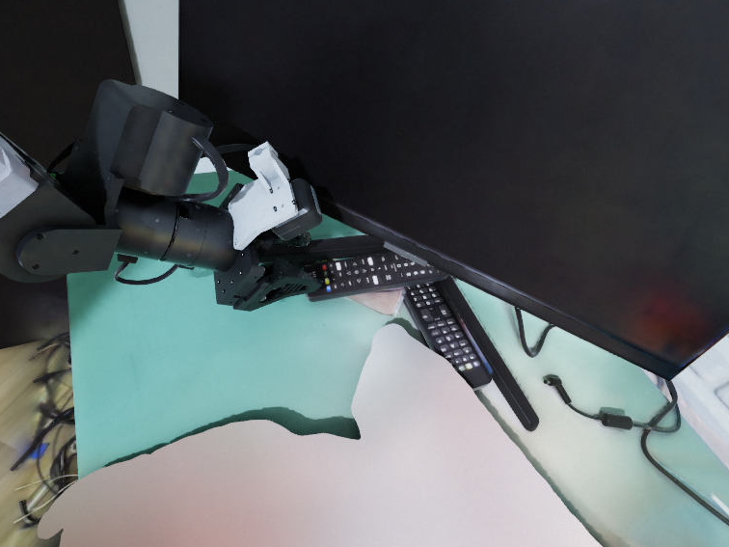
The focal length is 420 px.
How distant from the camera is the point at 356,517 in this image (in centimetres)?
32.6

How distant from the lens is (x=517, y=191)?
13.69 inches

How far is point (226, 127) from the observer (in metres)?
0.42

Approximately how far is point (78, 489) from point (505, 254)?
1.313 feet

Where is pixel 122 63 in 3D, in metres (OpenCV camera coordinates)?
(-0.409, -0.356, 0.709)

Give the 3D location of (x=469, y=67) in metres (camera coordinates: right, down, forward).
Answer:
(0.079, -0.155, 0.315)

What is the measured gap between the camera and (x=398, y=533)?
32.1 centimetres

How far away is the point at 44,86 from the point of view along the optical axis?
0.69m

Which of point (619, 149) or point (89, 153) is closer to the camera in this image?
point (89, 153)

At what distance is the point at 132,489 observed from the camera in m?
0.33

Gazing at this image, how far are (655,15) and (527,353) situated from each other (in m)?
0.32

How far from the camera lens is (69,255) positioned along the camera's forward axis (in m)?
0.27

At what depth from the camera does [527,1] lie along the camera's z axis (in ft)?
0.93

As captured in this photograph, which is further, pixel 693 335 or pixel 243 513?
pixel 693 335

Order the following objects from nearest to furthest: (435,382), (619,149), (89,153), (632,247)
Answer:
(89,153) → (619,149) → (632,247) → (435,382)

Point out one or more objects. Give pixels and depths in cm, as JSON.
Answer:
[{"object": "black cable", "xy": [697, 499], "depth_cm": 40.8}]

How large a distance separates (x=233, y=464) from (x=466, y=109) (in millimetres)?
344

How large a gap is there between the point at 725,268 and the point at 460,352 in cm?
24.2
